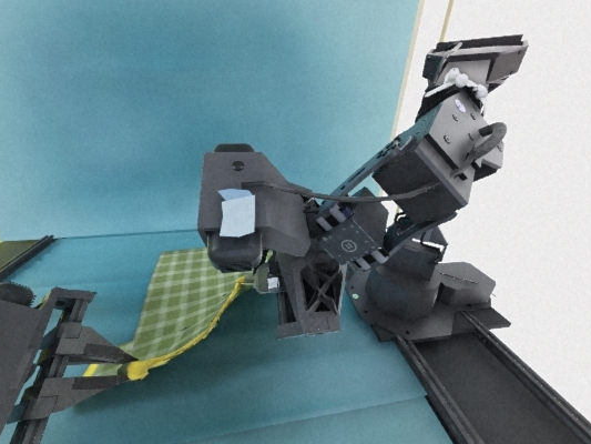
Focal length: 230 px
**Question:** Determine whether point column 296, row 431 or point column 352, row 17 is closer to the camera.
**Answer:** point column 296, row 431

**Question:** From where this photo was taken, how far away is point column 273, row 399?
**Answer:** 341 millimeters

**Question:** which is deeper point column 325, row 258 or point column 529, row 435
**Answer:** point column 529, row 435

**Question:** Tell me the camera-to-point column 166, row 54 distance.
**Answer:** 564 millimeters

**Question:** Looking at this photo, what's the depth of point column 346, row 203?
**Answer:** 167 millimeters

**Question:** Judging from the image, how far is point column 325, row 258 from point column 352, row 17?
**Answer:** 697 millimeters

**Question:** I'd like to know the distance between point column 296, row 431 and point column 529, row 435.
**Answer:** 315 millimeters

